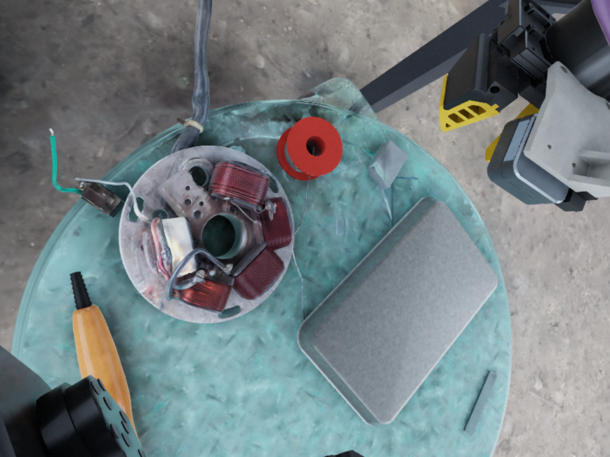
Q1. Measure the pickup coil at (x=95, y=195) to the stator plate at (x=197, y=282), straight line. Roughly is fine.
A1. 8 centimeters.

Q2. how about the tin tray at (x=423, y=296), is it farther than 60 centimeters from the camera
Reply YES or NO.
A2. NO.

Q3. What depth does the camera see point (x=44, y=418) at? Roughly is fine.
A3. 12 centimeters.

